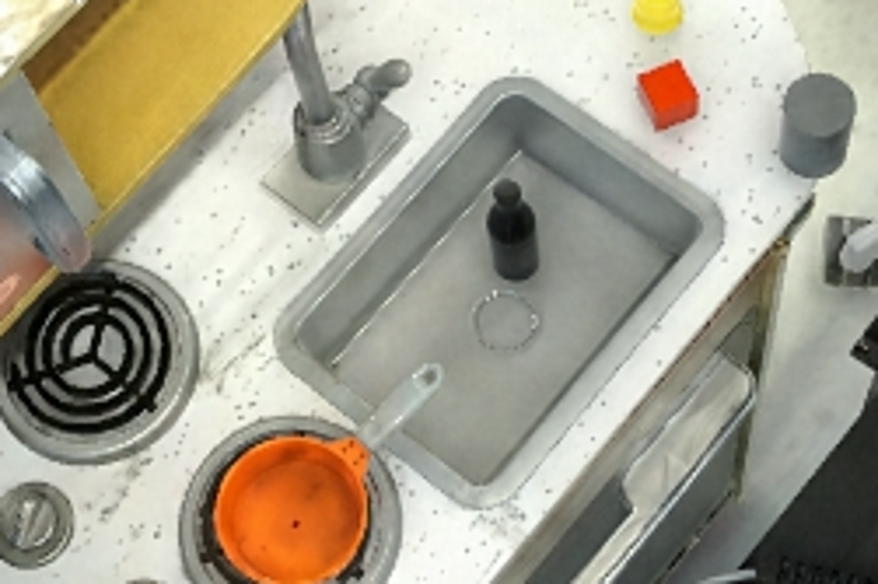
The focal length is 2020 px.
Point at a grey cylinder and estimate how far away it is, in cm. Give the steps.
Location: (816, 145)
Edge pixels: (780, 118), (849, 132)
Size in pixels = sqrt((849 - 780)^2 + (132 - 118)^2) = 70 px
True size ≈ 4.1 cm
Distance = focal length * true size / size in pixels = 2020 * 4.1 / 70 = 118.3 cm
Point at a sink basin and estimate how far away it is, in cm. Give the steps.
Location: (641, 236)
Edge pixels: (388, 192), (612, 377)
Size in pixels = sqrt((612 - 388)^2 + (377 - 192)^2) = 291 px
True size ≈ 18.6 cm
Distance = focal length * true size / size in pixels = 2020 * 18.6 / 291 = 129.1 cm
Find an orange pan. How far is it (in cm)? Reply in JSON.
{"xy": [295, 543], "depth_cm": 118.7}
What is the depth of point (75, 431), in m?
1.244
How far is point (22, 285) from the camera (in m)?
1.029
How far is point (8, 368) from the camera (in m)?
1.280
